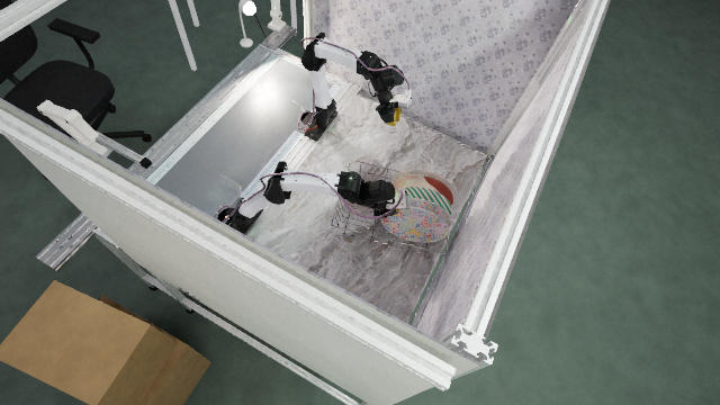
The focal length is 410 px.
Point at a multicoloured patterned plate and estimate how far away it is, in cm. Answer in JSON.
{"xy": [416, 221], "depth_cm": 149.8}
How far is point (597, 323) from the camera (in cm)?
238.8
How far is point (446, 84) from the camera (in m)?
1.799
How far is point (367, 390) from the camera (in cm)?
119.0
